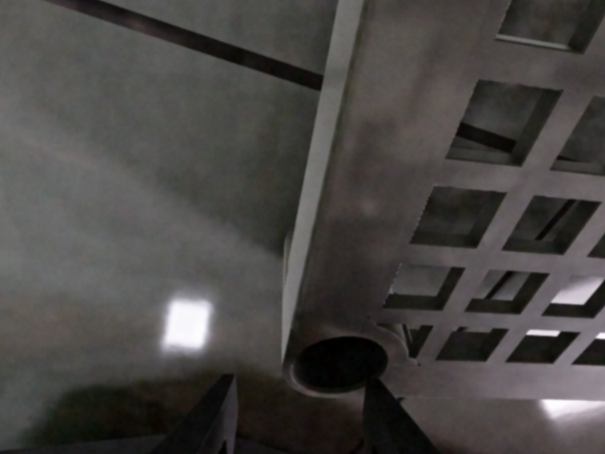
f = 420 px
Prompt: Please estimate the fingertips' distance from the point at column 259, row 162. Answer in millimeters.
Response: 67mm

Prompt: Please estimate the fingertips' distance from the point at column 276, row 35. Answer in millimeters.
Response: 90mm

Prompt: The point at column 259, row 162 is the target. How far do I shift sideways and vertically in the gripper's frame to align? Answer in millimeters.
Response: left by 13mm, up by 48mm

